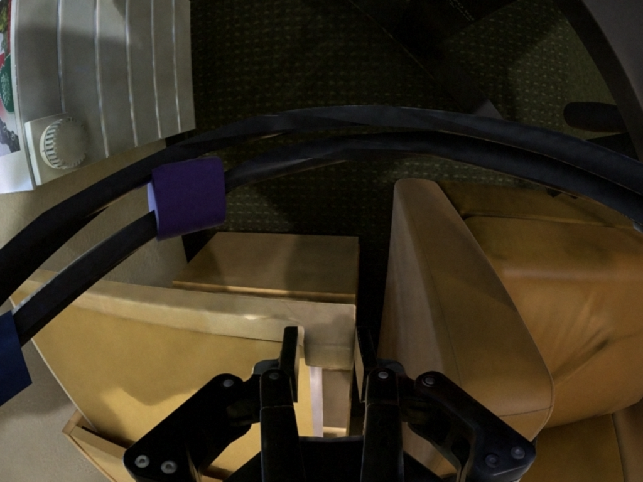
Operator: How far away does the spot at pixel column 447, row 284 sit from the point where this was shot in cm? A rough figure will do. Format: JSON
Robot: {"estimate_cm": 34}
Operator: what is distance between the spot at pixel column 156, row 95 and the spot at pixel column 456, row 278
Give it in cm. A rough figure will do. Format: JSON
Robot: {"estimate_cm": 57}
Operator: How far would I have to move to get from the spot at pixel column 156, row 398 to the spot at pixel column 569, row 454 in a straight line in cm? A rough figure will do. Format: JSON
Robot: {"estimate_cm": 90}
